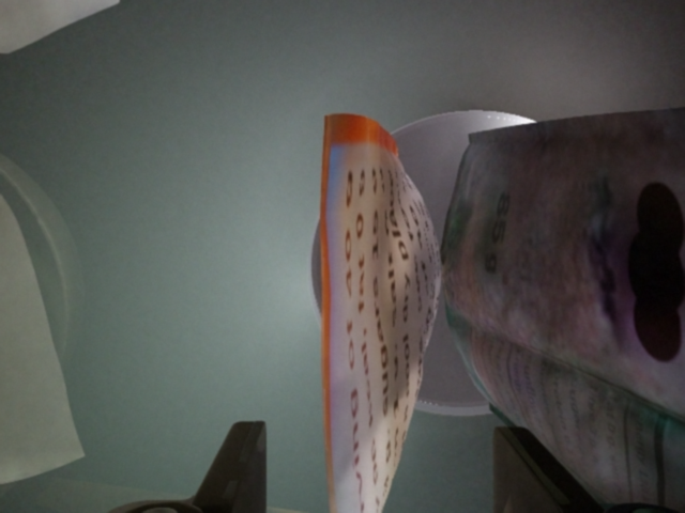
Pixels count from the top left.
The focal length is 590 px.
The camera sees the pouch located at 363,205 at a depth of 14 centimetres.
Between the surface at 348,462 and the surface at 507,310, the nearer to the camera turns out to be the surface at 348,462.
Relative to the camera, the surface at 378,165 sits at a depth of 16 centimetres.
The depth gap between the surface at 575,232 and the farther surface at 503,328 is 5 centimetres.
